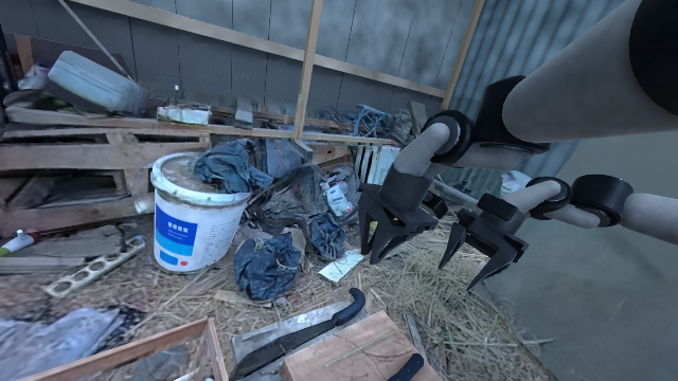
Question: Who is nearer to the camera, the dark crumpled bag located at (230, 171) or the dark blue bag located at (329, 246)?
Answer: the dark crumpled bag

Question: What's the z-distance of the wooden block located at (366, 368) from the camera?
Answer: 45.5 cm

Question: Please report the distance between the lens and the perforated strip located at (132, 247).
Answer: 86.8 cm

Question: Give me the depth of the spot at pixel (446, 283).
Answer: 96.4 cm

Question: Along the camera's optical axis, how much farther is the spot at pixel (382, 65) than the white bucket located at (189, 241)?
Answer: 101.8 cm

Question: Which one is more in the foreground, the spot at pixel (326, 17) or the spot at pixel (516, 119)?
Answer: the spot at pixel (516, 119)

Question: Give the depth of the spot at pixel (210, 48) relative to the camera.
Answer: 127.1 cm

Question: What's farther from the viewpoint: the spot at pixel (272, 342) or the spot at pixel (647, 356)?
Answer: the spot at pixel (647, 356)

